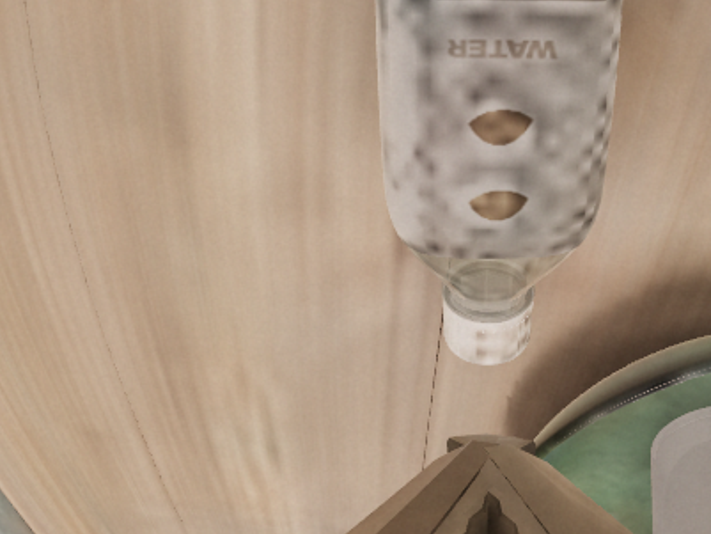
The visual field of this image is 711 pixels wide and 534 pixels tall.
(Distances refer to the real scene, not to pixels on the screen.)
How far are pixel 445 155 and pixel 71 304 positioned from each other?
0.657 feet

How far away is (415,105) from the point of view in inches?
5.30

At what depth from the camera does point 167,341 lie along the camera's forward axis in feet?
0.905

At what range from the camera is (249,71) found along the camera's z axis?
0.193m

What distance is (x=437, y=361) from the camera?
264mm

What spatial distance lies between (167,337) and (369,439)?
107mm

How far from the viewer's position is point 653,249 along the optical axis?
21.5cm

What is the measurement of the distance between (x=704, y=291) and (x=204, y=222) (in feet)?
0.635

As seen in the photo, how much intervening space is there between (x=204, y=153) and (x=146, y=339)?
0.338 feet

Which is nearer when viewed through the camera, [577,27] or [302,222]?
[577,27]

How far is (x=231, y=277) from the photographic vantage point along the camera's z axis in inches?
9.75

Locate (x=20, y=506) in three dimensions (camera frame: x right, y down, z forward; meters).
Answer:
(-0.257, 0.172, 0.416)

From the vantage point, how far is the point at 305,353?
0.270 metres

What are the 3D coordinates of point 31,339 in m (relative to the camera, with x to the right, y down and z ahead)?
(-0.161, 0.034, 0.289)

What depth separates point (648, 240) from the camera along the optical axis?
213mm

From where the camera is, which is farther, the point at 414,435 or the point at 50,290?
the point at 414,435

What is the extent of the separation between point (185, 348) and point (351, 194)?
0.370 feet

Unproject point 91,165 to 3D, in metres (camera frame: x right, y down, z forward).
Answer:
(-0.098, -0.036, 0.222)

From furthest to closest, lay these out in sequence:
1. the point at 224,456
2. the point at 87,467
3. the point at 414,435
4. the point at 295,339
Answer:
the point at 87,467
the point at 224,456
the point at 414,435
the point at 295,339

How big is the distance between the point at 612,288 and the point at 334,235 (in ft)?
0.349

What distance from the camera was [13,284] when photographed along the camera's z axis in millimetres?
267

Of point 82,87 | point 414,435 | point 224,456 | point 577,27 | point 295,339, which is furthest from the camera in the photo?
point 224,456
